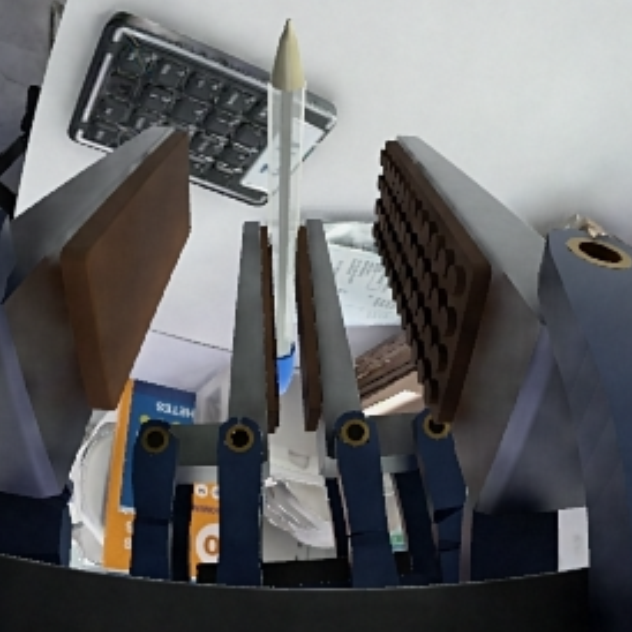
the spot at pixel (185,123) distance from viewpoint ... 28.2 cm
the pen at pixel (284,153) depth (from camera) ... 11.5 cm
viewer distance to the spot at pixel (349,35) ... 25.2 cm
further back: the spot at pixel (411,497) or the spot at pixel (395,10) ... The spot at pixel (395,10)
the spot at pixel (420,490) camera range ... 13.6 cm
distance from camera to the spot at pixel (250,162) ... 31.5 cm
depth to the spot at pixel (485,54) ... 25.9 cm
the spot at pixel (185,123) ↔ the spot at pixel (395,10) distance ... 13.1 cm
